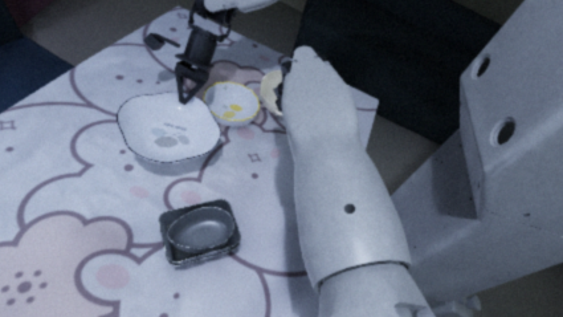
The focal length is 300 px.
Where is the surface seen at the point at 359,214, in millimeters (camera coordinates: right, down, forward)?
(72, 51, 265)

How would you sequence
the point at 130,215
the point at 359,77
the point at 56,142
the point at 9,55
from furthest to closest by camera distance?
the point at 359,77 > the point at 9,55 > the point at 56,142 > the point at 130,215

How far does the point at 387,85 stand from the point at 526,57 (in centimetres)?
178.9

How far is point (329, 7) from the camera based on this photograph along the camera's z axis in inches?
81.30

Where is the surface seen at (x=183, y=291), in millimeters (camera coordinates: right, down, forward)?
(-173, 241, 553)

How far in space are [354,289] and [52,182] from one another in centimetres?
63.5

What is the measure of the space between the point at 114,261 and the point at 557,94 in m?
0.66

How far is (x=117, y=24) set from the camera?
2.11m

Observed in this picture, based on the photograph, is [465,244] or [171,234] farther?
[171,234]

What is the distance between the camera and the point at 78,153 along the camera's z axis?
676 mm

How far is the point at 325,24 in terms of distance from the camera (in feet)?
6.28

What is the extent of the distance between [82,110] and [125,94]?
0.330 feet

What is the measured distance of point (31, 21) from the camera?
1.94 m

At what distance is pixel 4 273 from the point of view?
51.7 cm

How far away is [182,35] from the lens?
100.2 centimetres

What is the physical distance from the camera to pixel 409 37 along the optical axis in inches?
83.07

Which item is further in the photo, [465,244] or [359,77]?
[359,77]
